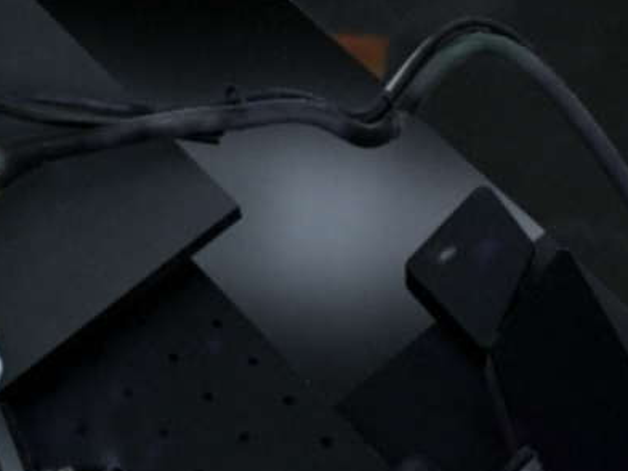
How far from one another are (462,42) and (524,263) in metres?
0.139

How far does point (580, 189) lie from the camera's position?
1480 mm

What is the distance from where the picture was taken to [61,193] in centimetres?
60.1

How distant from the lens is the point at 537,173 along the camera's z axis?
1.494 m

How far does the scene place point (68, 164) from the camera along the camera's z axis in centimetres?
60.8

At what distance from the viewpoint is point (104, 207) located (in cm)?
59.6

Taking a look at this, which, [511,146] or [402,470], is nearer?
[402,470]

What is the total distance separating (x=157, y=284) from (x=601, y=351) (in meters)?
0.205

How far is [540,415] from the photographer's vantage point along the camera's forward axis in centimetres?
55.3

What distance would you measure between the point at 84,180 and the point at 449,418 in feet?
0.649

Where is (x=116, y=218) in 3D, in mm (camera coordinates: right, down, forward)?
(-89, -8, 593)

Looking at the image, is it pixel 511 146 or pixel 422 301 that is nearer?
pixel 422 301

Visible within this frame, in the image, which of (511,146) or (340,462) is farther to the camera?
(511,146)

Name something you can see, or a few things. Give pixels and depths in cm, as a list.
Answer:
- small black box (497, 266): 59.7 cm

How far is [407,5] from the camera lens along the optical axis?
162.2 centimetres

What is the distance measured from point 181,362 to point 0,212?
0.351 feet

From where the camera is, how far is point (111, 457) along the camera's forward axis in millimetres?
576

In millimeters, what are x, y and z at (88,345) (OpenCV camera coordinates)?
(-103, 50, 603)
